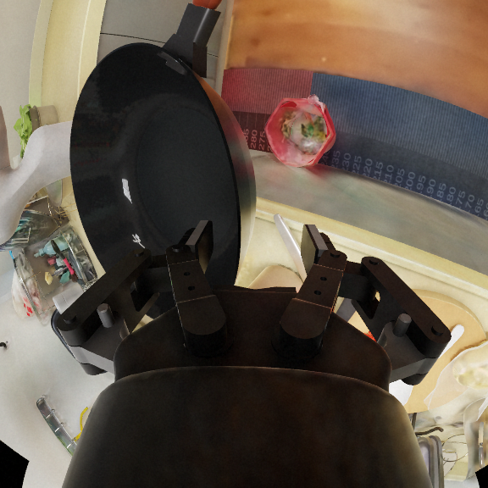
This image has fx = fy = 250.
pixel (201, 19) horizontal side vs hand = left
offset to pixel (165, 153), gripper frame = 10.7 centimetres to the left, then 4.4 centimetres up, then 13.5 centimetres forward
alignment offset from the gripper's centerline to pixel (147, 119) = 13.3 centimetres to the left, then 8.7 centimetres up
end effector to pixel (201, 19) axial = 1.8 centimetres
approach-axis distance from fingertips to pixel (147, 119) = 15.0 centimetres
